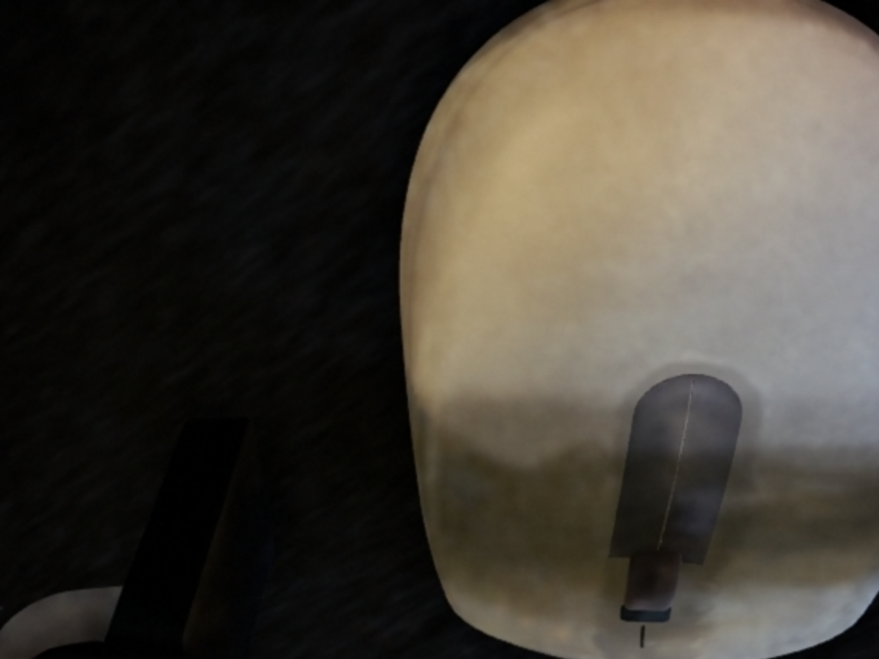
<question>How far left/right must the TCP travel to sit in line with point (256, 45)? Give it in centimeters.</question>
<answer>Left by 4.1 cm</answer>
<question>How far does point (57, 105) sit to either side of the jaws? Give it in centimeters.</question>
<answer>Left by 6.5 cm</answer>
<question>Give me the range from the camera to point (362, 193). Give it in centimeters.</question>
<answer>16.0 cm</answer>
<question>With respect to the gripper, is point (362, 193) located on the left or on the right?</question>
<answer>Left</answer>
